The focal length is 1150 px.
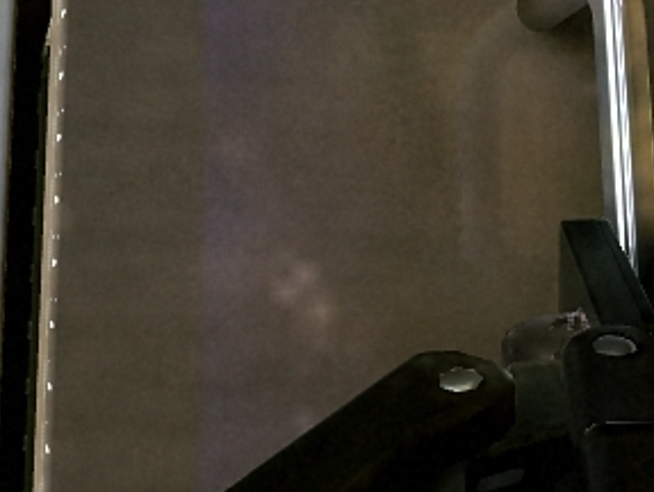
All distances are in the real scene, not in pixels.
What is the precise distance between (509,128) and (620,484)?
0.341 feet

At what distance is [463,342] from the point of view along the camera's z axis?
184 mm

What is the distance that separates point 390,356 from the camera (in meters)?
0.180

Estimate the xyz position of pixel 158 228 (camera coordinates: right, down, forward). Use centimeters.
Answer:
(-2.4, -0.3, 17.2)

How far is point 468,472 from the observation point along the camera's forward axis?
0.391 ft

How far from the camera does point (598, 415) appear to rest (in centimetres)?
11.4

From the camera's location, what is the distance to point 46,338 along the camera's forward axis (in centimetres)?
16.8

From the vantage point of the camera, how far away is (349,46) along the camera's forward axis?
0.186m

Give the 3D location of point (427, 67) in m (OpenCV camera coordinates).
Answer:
(0.017, -0.030, 0.190)

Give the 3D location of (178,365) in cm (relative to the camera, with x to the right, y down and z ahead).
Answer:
(-2.1, 1.7, 17.0)

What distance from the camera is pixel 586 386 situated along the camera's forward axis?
11.9 centimetres

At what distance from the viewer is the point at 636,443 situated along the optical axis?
102 mm

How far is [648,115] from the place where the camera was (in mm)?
166
